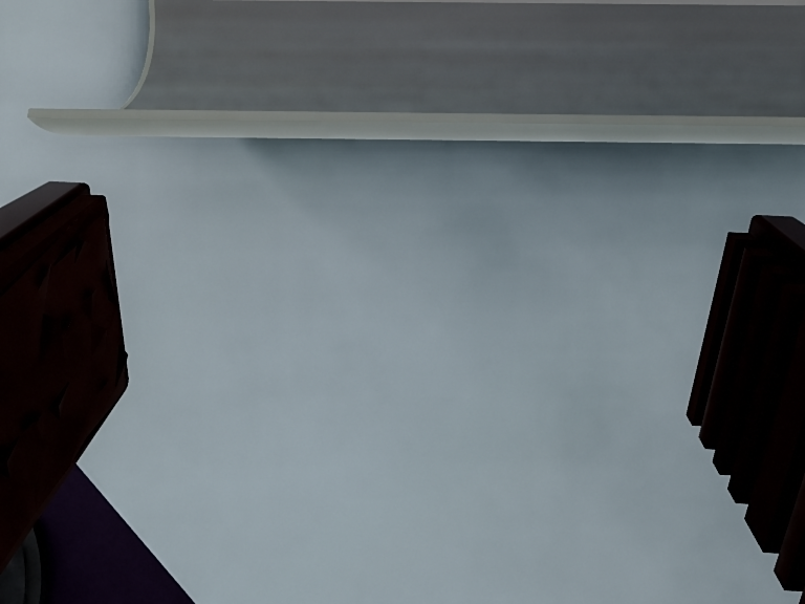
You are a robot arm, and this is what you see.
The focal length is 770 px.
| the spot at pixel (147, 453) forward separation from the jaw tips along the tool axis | 6.1 cm |
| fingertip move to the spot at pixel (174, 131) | 3.2 cm to the left, 1.1 cm up, 3.2 cm forward |
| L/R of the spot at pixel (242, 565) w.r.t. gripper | left |
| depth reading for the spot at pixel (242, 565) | 16.2 cm |
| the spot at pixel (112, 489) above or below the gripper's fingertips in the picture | below |
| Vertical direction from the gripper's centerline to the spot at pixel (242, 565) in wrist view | down |
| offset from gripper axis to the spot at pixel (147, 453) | 5.6 cm to the left, 6.3 cm down |
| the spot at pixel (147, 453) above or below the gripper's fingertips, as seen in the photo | below |
